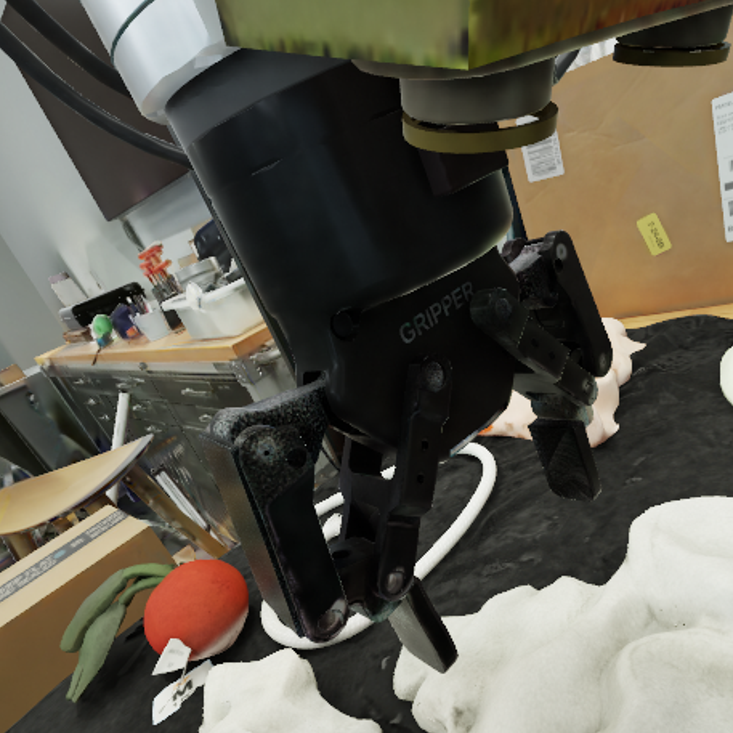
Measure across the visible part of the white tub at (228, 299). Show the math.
Physical size ≈ 18.2 cm
Edge pixels: (189, 266), (224, 336)
Size in the image = sqrt((224 - 189)^2 + (336 - 266)^2) = 78 px
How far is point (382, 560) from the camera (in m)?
0.147
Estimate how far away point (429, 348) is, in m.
0.156
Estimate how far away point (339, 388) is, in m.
0.137
